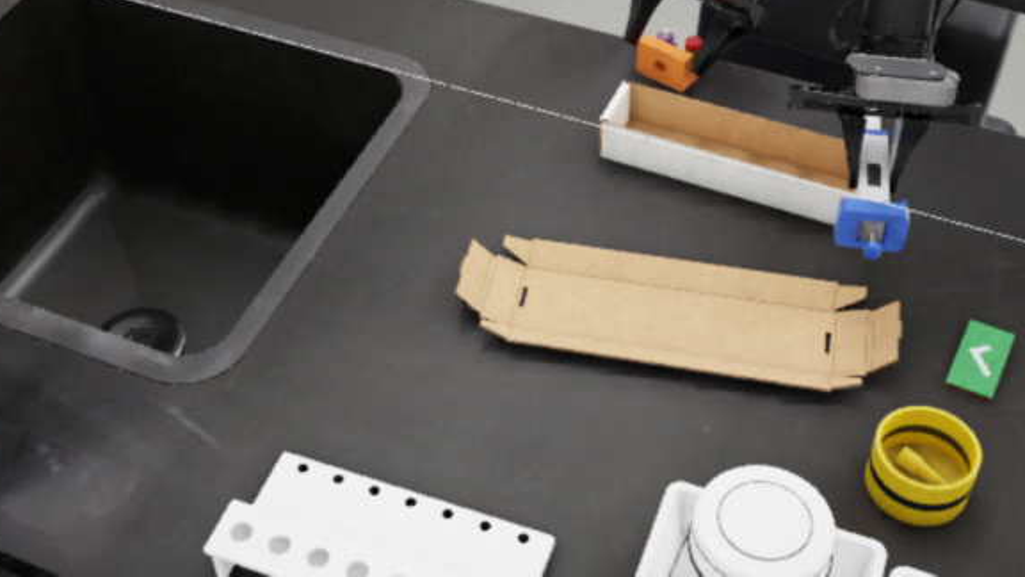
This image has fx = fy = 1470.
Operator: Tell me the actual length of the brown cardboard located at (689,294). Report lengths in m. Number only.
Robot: 0.39
